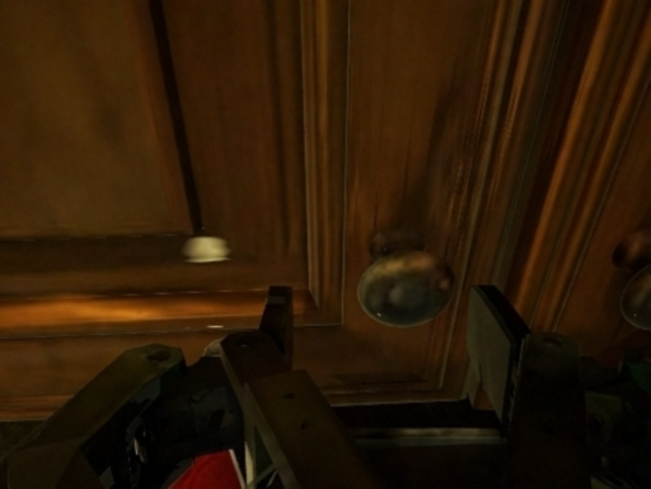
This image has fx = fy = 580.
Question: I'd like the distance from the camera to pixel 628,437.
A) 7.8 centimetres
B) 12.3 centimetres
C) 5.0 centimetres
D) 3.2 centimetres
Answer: B) 12.3 centimetres

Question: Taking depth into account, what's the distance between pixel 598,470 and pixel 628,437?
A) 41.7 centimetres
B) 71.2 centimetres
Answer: B) 71.2 centimetres

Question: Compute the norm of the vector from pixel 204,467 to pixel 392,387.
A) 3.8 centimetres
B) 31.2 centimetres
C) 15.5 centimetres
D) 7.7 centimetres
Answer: B) 31.2 centimetres

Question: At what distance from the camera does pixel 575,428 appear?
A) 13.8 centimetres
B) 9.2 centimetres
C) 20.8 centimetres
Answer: B) 9.2 centimetres

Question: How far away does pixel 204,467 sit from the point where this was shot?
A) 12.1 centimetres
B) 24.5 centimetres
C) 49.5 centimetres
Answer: C) 49.5 centimetres

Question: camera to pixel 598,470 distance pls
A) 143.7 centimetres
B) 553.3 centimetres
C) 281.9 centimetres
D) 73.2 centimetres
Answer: D) 73.2 centimetres

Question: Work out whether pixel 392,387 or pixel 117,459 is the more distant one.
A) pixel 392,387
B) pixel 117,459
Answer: A) pixel 392,387

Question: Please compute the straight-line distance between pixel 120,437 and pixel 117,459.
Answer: 0.4 centimetres.

